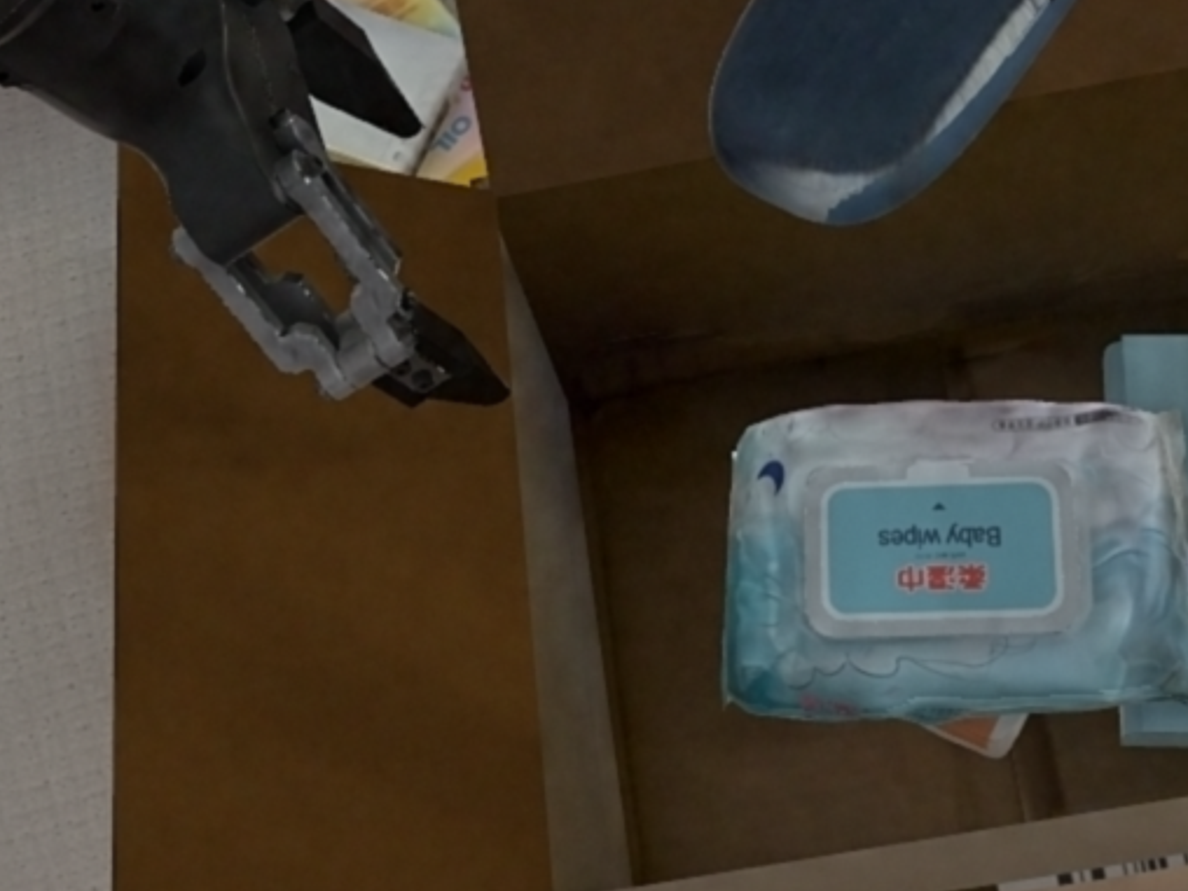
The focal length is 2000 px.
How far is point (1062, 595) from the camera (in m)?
0.685
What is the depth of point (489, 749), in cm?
57.4
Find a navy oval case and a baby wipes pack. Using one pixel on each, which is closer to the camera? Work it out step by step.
Navy oval case: pixel (955, 3), depth ≈ 47.9 cm
Baby wipes pack: pixel (833, 602), depth ≈ 69.3 cm
Comparison: 47.9 < 69.3
Closer to the camera: navy oval case
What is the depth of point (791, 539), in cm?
70.5
